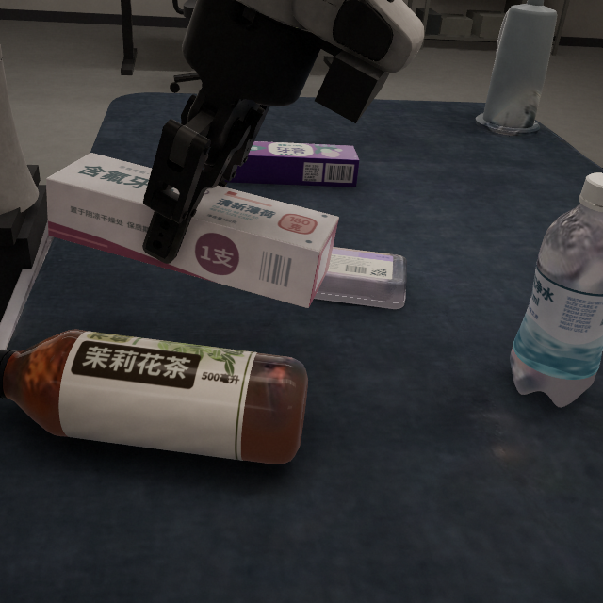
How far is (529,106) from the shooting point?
1.07 meters

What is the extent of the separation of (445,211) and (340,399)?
38.2 centimetres

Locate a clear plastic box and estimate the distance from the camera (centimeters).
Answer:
(346, 273), 59.2 centimeters

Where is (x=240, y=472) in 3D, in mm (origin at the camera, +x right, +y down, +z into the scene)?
(-37, 105, 417)

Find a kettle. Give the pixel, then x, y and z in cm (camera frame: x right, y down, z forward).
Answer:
(510, 85), at (32.3, -33.5, 105.3)

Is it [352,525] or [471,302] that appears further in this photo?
[471,302]

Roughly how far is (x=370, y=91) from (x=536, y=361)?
236mm

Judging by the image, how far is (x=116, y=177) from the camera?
464 millimetres

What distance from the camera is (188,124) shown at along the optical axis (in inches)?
14.68

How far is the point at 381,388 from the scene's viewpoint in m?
0.50

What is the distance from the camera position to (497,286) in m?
0.65

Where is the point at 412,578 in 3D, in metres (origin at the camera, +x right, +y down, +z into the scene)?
(0.059, 0.147, 0.360)

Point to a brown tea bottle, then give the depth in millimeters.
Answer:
(102,393), 392 millimeters

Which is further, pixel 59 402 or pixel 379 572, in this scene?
pixel 59 402

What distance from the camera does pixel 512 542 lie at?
38.6cm

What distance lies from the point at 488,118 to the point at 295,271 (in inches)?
30.91

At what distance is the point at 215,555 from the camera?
36.4 cm

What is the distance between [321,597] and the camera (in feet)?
1.14

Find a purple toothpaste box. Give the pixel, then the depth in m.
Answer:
(290, 162), 0.813 m

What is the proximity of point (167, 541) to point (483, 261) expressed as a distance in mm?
444
